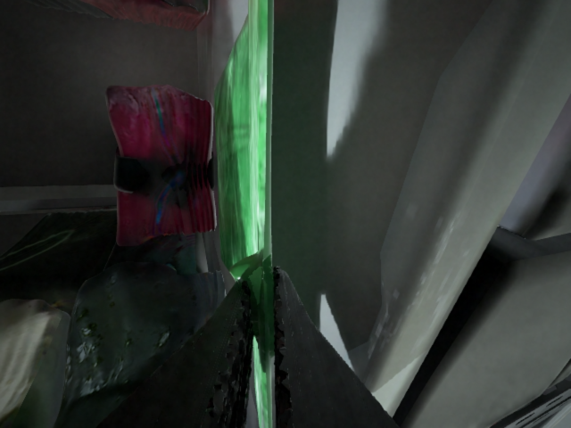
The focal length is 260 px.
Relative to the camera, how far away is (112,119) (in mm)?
293

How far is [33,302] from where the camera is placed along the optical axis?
0.957 feet

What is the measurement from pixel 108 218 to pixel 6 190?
0.206m

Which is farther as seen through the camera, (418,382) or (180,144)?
(180,144)

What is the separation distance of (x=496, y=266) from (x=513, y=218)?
0.019 meters

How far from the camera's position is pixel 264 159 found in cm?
7.5

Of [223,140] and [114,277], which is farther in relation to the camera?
[114,277]

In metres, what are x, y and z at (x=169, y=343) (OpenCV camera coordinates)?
(-0.129, 0.145, 0.287)

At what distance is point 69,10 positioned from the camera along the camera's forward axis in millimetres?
408

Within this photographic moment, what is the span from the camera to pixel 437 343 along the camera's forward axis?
0.114m

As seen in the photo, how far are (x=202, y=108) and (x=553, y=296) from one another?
0.344 metres

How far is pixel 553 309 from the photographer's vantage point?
130 millimetres

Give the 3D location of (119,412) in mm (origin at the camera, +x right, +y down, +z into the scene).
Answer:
(-26, 31, 41)

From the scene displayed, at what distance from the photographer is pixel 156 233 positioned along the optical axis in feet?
1.169

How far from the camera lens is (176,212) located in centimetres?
35.3

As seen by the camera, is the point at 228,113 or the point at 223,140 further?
the point at 223,140

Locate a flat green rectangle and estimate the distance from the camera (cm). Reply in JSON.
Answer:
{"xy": [246, 121], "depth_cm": 15.2}

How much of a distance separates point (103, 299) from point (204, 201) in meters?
0.171
